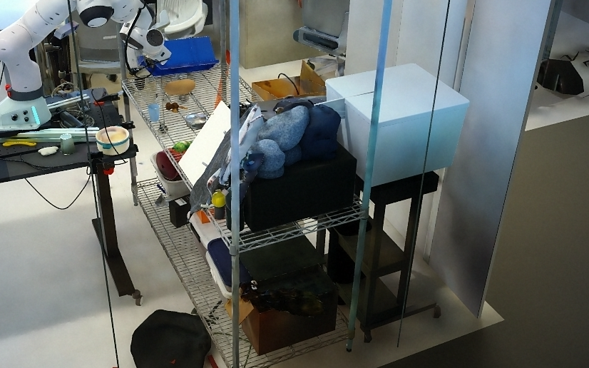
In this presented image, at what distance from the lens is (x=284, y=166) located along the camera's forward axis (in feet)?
7.989

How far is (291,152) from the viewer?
7.959 ft

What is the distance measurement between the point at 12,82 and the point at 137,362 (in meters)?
1.166

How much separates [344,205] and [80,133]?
3.475 feet

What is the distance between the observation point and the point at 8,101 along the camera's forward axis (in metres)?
2.755

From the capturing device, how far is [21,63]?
8.672ft

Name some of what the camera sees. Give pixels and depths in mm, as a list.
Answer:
- black backpack (166, 354): 2797 mm
- black storage bin (276, 207): 2435 mm
- brown carton (303, 316): 2667 mm

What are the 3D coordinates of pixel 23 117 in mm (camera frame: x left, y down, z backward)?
(1039, -255, -2769)

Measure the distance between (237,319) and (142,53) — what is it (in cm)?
121.2

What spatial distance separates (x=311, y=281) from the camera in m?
2.874

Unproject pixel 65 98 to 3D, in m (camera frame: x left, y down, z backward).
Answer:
(0.994, -0.372, -3.137)

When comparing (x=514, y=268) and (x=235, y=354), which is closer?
(x=235, y=354)

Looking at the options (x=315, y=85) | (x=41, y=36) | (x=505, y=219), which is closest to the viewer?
(x=41, y=36)

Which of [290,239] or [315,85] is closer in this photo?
[290,239]

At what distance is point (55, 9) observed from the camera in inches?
98.44

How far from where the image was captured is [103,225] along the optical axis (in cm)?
319.4

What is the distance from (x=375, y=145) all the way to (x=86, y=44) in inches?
90.61

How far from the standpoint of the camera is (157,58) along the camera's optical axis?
304.8cm
